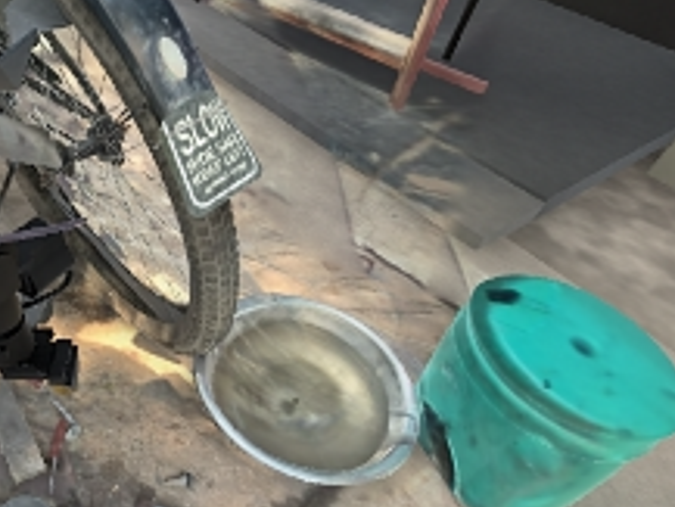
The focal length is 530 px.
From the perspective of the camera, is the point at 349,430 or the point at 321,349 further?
the point at 321,349

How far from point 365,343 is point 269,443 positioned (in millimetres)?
274

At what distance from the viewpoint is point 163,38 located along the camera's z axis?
1.532 feet

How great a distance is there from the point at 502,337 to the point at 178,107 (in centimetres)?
57.6

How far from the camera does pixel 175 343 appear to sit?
31.32 inches

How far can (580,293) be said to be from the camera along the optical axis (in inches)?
39.09

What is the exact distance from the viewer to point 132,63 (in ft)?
1.537

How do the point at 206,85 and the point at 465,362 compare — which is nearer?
the point at 206,85

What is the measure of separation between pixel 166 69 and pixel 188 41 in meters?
0.036

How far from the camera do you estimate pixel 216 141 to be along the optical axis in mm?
494

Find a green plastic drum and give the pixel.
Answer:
(539,418)

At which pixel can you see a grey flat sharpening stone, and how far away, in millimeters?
(10, 424), 714 millimeters

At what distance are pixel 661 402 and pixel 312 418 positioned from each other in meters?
0.478

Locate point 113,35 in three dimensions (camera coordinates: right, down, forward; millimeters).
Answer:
(-200, -194, 466)

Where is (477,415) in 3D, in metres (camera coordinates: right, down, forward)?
(0.199, 0.245, 0.855)

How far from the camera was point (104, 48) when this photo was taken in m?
0.485

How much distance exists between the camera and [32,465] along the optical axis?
0.682 m

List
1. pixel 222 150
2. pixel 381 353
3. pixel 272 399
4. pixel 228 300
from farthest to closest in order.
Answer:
1. pixel 381 353
2. pixel 272 399
3. pixel 228 300
4. pixel 222 150

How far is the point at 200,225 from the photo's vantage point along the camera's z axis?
0.554 m
